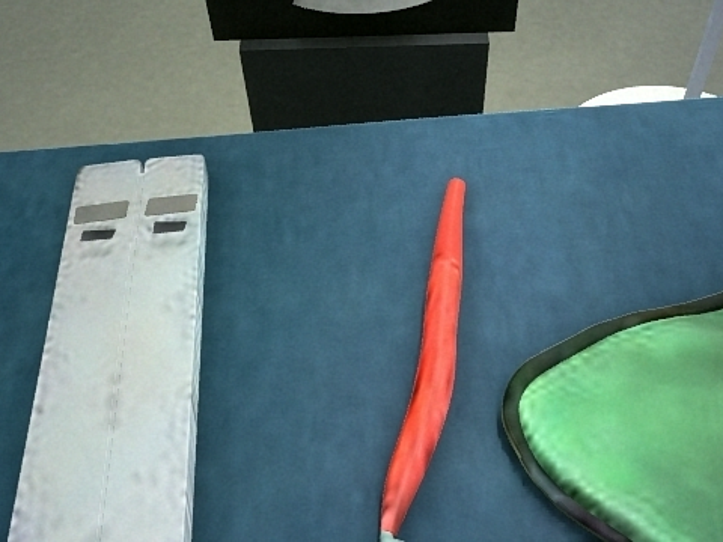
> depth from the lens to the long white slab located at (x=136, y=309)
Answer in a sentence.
From where the picture was taken, the long white slab located at (x=136, y=309) is about 350 millimetres away.
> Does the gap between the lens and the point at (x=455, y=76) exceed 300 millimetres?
Yes.
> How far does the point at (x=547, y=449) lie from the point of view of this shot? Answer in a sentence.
The camera sees the point at (x=547, y=449) at a depth of 307 millimetres.
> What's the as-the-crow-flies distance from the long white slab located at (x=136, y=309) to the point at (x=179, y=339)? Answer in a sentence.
The real-world distance between the long white slab located at (x=136, y=309) and the point at (x=179, y=339) is approximately 25 millimetres.
